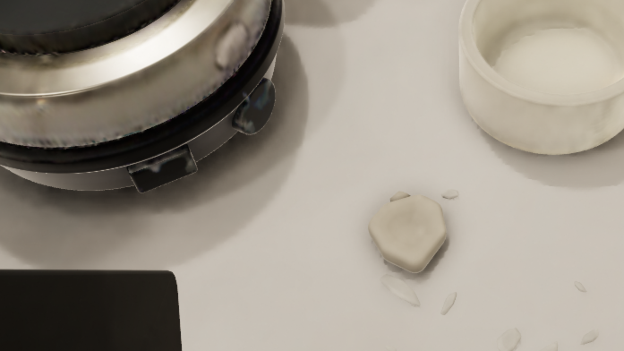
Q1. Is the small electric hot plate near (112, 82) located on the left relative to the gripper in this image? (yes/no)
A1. Yes.

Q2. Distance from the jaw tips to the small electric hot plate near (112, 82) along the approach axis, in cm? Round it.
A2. Approx. 18 cm.

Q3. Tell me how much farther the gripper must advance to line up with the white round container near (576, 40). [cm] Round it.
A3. Around 27 cm forward.

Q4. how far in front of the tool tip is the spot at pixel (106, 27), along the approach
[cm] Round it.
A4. Approximately 19 cm.

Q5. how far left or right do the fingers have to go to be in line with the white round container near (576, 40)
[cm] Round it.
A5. Maybe 6 cm right.

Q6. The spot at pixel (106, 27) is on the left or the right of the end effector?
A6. That's left.

